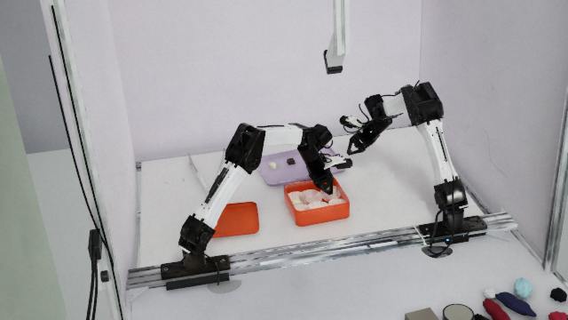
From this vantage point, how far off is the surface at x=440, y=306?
6.3 feet

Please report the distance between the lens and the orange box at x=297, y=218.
7.5 feet

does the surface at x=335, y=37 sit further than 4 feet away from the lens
yep

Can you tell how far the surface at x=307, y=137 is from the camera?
7.4 feet

